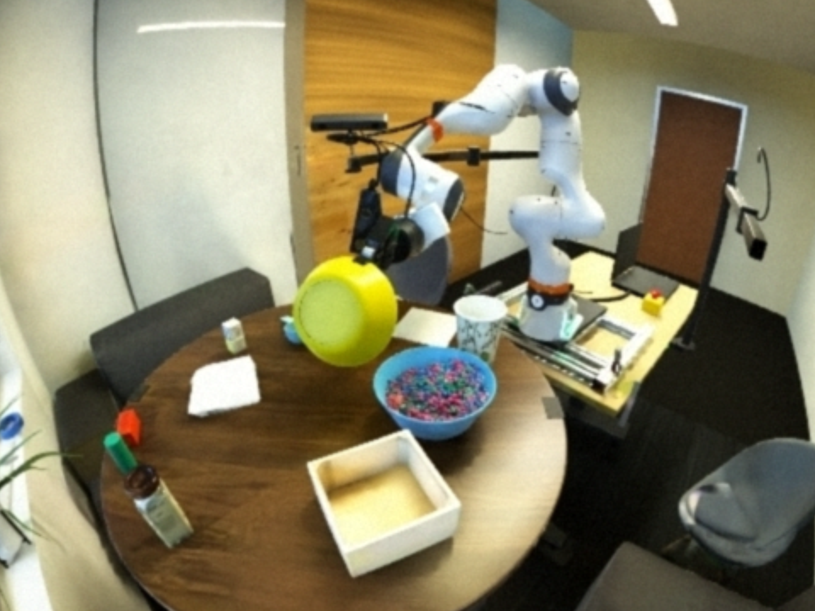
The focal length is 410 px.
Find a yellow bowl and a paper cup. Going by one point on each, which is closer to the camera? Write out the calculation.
Yellow bowl: pixel (359, 325), depth ~ 56.3 cm
Paper cup: pixel (483, 325), depth ~ 63.6 cm
Comparison: 56.3 < 63.6
Closer to the camera: yellow bowl
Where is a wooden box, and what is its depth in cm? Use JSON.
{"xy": [404, 489], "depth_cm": 48.3}
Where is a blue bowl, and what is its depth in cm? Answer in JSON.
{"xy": [440, 355], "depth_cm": 65.0}
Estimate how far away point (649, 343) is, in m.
1.201
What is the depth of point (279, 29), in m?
1.530
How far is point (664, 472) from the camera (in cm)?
175.0
